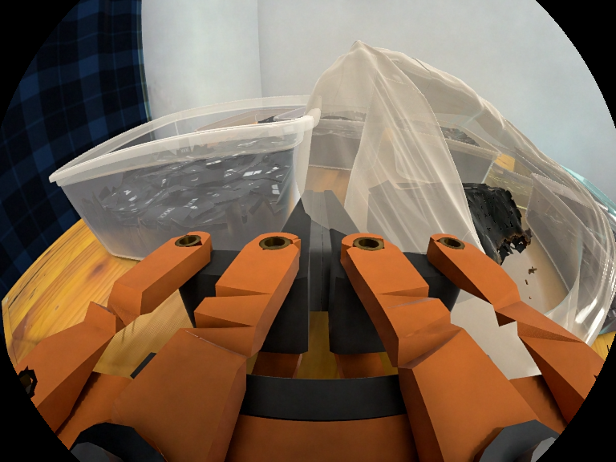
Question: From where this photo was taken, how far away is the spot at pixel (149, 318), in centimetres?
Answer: approx. 8.8cm

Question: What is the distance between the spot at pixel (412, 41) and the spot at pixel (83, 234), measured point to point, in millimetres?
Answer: approx. 644mm

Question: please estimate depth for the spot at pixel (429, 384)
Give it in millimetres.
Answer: approx. 14mm

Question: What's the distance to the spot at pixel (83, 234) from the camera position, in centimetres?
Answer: approx. 14.6cm

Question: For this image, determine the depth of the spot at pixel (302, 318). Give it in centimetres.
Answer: approx. 4.3cm

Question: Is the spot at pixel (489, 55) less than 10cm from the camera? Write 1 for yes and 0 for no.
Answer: 0

